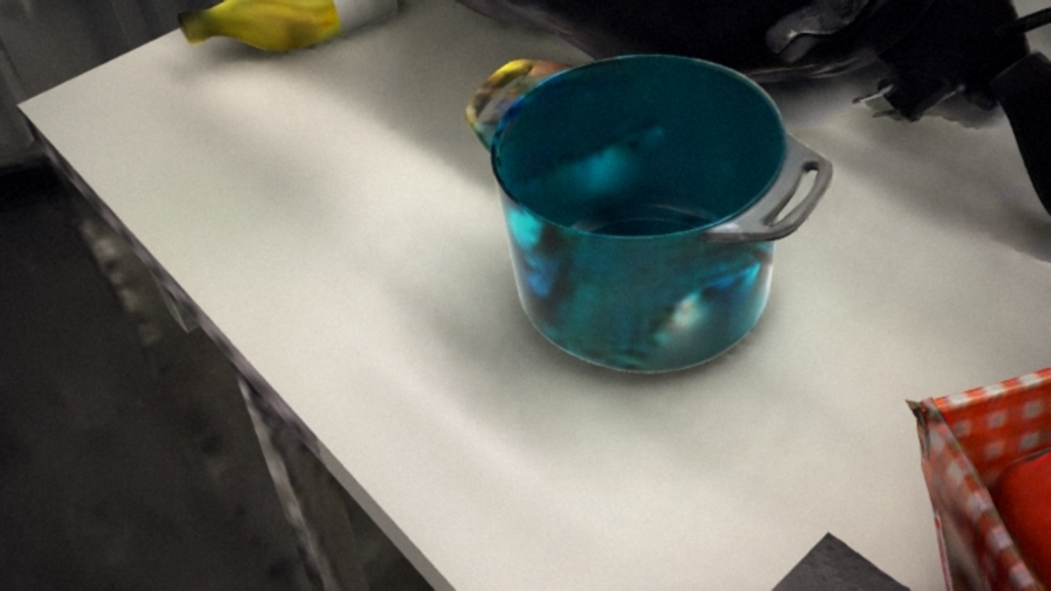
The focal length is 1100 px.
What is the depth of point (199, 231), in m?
0.54
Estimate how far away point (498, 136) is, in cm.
43.3
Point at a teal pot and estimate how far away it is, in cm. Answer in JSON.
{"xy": [606, 216], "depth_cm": 50.9}
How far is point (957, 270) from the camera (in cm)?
46.8
